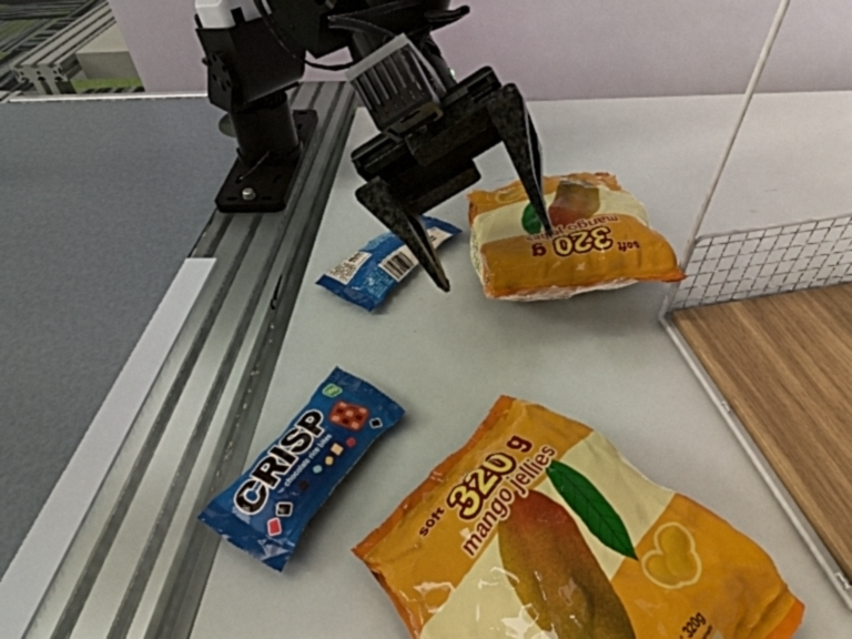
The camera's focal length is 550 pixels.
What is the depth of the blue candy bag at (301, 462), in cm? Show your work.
True size ≈ 13.1 cm
Endpoints: (237, 546), (365, 381)
Size in the image = √((365 − 237)² + (546 − 381)²) = 209 px
Distance = focal length × true size / size in the image = 550 × 13.1 / 209 = 34.5 cm
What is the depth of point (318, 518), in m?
0.34
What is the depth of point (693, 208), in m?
0.54
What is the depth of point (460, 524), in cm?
27.3
